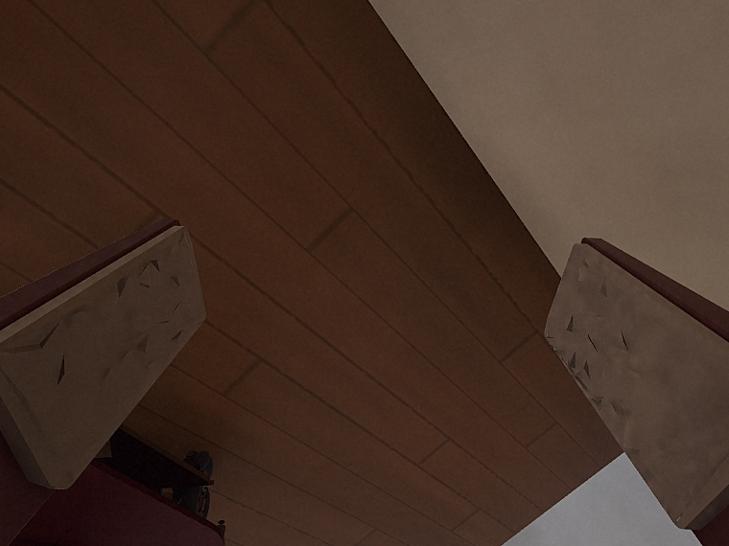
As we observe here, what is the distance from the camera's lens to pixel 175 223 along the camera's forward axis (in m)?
0.07

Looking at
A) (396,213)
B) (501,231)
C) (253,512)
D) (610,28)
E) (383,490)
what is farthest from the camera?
(383,490)

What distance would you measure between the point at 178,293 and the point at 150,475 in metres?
0.72

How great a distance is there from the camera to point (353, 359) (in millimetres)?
793

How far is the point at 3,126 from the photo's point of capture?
516 millimetres

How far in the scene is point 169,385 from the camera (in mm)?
727

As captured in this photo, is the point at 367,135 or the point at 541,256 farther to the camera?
the point at 541,256

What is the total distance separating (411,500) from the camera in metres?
1.02

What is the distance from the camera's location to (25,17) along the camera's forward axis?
0.48 metres

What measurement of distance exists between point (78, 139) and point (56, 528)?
0.60m

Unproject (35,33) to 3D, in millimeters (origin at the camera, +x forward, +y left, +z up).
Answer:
(484, 473, 345)

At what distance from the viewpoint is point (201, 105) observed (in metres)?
0.55

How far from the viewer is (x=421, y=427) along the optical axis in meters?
0.92

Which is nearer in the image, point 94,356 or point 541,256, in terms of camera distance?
point 94,356

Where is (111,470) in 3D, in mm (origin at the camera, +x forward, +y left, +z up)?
(500, 373, -292)

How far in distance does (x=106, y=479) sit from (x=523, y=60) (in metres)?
0.78

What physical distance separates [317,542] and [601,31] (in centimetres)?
128.7

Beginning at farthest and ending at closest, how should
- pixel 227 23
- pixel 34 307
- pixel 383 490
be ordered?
pixel 383 490 → pixel 227 23 → pixel 34 307

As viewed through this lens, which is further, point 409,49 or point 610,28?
point 409,49

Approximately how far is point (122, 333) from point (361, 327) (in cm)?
72.4

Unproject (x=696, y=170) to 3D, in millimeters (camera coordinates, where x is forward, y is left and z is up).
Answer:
(298, -295, 92)

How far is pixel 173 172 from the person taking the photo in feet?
1.91

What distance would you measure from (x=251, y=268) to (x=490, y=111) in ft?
1.64
